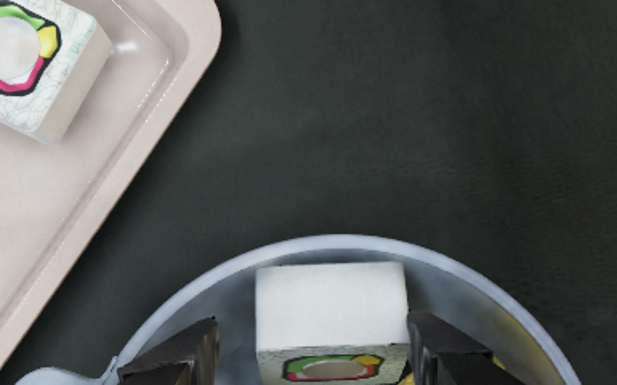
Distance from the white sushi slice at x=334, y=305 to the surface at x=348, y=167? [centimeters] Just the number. 6.2
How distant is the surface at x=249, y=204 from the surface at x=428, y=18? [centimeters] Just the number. 8.4
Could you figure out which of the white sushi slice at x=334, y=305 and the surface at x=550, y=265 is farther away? surface at x=550, y=265
